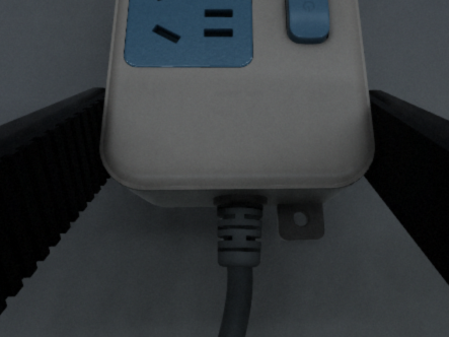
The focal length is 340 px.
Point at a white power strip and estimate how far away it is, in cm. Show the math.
Pixel: (182, 64)
Edges: (101, 125), (372, 125)
Span in the image = 372 − 101 = 271 px
Real span ≈ 6.8 cm
Distance from the camera = focal length × real span / span in the image = 340 × 6.8 / 271 = 8.5 cm
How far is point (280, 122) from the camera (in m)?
0.086
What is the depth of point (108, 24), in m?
0.195
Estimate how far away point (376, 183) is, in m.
0.086
